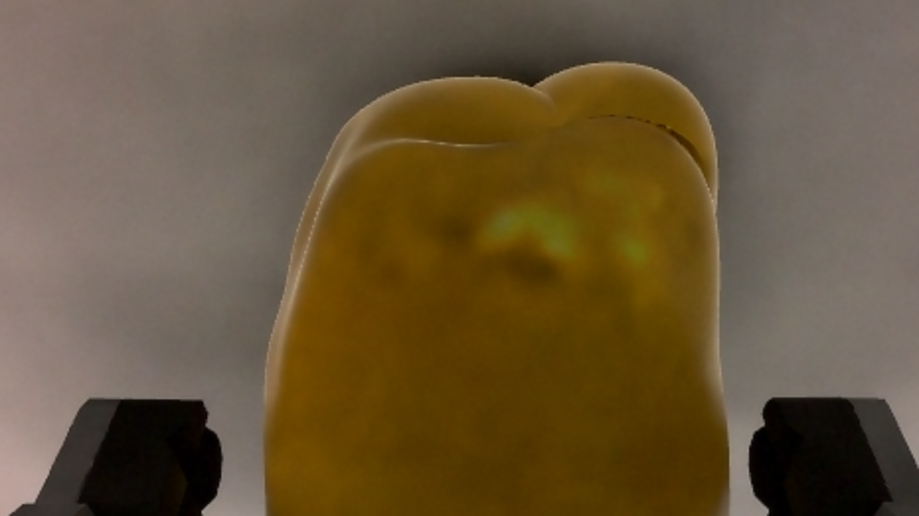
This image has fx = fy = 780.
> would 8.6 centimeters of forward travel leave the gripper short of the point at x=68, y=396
no
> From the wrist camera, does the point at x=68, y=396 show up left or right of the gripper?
left
